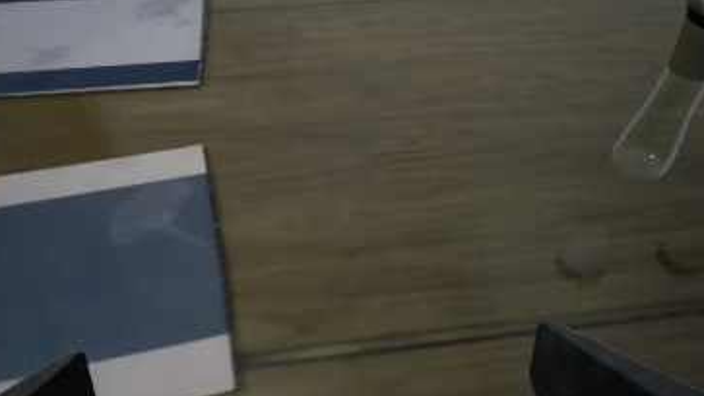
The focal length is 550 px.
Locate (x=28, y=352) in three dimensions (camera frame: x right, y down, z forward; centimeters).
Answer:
(-27.0, 12.8, 44.0)

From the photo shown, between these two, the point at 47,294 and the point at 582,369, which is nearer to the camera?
the point at 582,369

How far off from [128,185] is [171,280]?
14.1cm

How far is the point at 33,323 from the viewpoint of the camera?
18.03 inches

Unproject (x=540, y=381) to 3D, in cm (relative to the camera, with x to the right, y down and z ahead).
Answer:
(3.7, 3.6, 11.1)

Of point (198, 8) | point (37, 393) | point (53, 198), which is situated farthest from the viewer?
point (198, 8)

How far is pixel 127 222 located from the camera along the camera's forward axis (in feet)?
1.774

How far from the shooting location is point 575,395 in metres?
0.097

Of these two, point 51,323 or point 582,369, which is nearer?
point 582,369

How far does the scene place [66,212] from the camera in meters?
0.546

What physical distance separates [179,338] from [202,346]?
22 millimetres

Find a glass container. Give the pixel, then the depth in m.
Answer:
[672, 101], 0.554 m

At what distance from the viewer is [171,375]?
433 millimetres

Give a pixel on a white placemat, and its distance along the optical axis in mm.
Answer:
(66,55), 742 mm

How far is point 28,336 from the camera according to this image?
44.9 centimetres

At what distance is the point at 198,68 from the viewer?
0.731 meters

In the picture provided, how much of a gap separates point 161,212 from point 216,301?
12.8 cm

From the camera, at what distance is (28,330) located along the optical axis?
0.453 meters

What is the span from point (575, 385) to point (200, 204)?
505 mm
